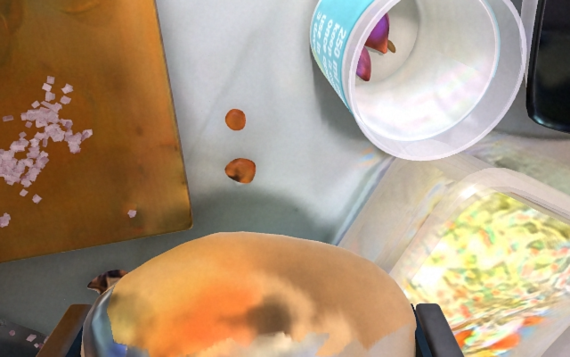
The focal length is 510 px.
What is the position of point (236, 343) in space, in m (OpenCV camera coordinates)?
(-0.009, 0.031, 0.095)

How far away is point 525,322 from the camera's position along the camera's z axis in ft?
0.969

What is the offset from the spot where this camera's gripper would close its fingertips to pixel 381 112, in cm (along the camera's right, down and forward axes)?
(5.2, -7.1, 9.9)

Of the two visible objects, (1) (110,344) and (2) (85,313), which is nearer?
(1) (110,344)

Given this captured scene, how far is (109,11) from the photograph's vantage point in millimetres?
218

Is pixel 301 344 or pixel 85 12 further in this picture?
pixel 85 12

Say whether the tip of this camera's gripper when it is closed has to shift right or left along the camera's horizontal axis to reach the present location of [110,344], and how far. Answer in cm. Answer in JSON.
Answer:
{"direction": "left", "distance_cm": 2.6}

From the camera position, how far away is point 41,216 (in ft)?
0.836

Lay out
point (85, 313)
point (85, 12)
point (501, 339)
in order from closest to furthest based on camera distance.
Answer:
1. point (85, 313)
2. point (85, 12)
3. point (501, 339)

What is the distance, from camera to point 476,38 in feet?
0.683

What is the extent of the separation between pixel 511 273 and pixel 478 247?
0.082 feet

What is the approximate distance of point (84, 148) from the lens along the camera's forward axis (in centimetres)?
24.3

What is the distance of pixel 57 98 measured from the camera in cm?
23.0

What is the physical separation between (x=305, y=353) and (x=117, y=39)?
17.7cm

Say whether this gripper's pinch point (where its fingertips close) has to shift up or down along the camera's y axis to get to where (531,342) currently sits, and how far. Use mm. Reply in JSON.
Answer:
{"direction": "down", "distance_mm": 60}

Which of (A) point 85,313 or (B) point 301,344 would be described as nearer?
(B) point 301,344

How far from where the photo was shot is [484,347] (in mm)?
303

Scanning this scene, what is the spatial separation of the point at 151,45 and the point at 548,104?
18.2cm

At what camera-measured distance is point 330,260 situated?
0.115 meters

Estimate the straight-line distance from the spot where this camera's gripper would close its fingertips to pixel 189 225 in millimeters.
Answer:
147

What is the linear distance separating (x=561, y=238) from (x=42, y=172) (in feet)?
0.867

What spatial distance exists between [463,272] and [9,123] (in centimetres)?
22.6

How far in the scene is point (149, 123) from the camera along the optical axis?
0.243 metres

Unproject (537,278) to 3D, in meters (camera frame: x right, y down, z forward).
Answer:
(0.132, 0.052, 0.265)

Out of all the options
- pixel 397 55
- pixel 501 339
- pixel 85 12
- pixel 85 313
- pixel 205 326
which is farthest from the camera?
pixel 501 339

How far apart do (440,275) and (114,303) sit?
0.184 meters

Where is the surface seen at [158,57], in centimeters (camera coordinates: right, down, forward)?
(-5.7, -5.5, 23.0)
